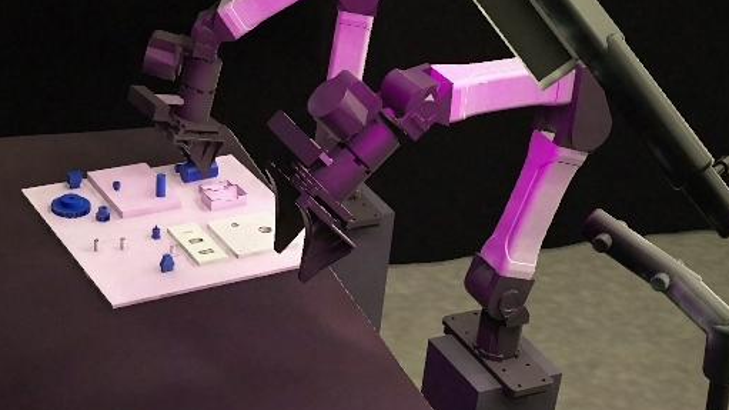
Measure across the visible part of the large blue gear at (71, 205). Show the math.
Physical span ≈ 6.2 cm
Edge pixels: (51, 205), (90, 205)
Span in pixels = 90 − 51 = 39 px
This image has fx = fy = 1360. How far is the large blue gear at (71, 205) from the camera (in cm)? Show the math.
Distance = focal length × physical span ÷ span in pixels = 1360 × 6.2 ÷ 39 = 216.2 cm
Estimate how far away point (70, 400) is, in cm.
175.0
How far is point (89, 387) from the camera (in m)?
1.777
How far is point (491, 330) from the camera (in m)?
1.891
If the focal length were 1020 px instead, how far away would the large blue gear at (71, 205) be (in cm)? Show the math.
Distance = focal length × physical span ÷ span in pixels = 1020 × 6.2 ÷ 39 = 162.2 cm
